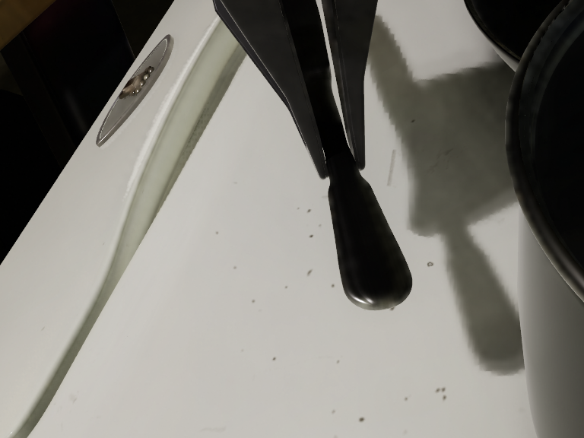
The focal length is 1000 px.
How far back from point (133, 436) is point (72, 123) along the optical axis? Answer in a sentence. Answer: From the camera, point (72, 123) is more distant than point (133, 436) by 44 cm.
What's the camera depth reading for point (50, 362)? Answer in a sentence. Answer: Point (50, 362) has a depth from the camera of 41 cm.
Range to point (553, 317)? Answer in a sentence. Answer: The estimated depth of point (553, 317) from the camera is 24 cm.
Tell me the distance between the camera and point (55, 122). Answer in a sentence. Answer: From the lens, point (55, 122) is about 81 cm away.
What is the distance between point (133, 436) and point (72, 123), measured point to point? Answer in a sentence. Answer: The estimated distance from point (72, 123) to point (133, 436) is 48 cm.
